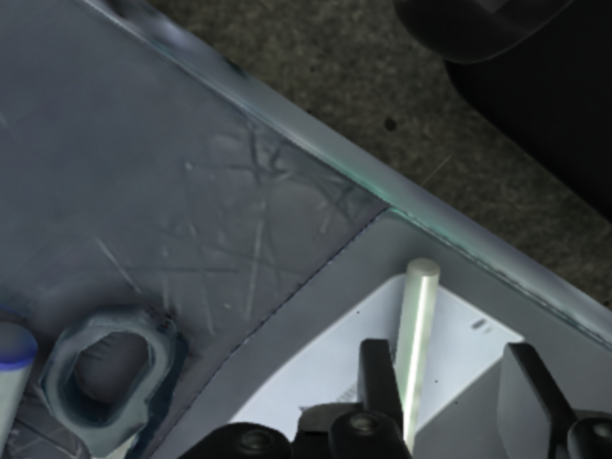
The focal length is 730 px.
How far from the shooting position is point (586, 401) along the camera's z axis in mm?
202

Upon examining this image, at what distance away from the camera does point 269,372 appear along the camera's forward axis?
20.3cm

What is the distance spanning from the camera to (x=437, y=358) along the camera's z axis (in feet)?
0.647

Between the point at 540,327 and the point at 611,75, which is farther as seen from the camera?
the point at 611,75

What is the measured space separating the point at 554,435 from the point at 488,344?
65 millimetres

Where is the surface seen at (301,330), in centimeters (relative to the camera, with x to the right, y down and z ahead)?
(-0.1, 2.7, 19.5)

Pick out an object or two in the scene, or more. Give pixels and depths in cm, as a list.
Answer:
- scissors (138, 421): 20.4 cm

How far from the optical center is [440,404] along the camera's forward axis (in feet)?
0.674

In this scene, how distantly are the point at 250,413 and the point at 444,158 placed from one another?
78.4cm

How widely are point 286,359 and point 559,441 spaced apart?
0.087 m

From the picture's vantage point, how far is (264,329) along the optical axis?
0.640ft

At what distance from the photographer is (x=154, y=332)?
0.619ft

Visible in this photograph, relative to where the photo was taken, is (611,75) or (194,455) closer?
(194,455)

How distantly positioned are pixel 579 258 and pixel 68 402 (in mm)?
933

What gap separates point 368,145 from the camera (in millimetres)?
952

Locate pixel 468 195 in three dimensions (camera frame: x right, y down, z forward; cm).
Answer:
(21.9, -4.5, 98.1)

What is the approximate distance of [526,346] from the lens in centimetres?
16.0

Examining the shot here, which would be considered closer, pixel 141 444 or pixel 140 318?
pixel 140 318
